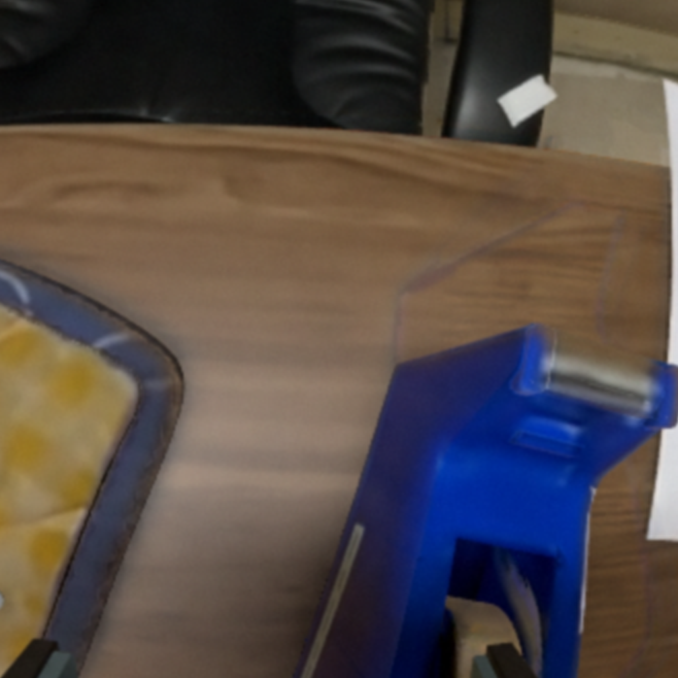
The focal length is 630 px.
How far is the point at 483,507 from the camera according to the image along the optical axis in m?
0.166

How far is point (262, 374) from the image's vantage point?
22.8cm

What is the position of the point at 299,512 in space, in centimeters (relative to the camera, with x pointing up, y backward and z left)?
(-6.2, -22.1, 1.3)

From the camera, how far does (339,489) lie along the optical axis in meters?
0.224

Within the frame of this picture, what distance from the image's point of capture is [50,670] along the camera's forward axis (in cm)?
7.7

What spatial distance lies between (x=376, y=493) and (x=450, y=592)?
0.167 ft

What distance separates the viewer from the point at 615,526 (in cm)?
23.1

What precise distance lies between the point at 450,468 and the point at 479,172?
0.444 ft

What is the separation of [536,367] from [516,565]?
0.294ft

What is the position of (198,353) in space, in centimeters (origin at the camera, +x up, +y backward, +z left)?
(-0.5, -22.7, 5.1)

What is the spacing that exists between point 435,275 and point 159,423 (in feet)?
0.383

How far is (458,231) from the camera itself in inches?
9.67

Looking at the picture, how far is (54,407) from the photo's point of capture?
207 millimetres

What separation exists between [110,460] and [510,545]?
0.136 m

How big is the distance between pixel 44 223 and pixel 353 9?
497 millimetres

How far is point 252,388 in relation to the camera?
0.745 ft

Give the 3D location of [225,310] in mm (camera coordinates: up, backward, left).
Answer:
(11, -231, 42)

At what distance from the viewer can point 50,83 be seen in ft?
1.806
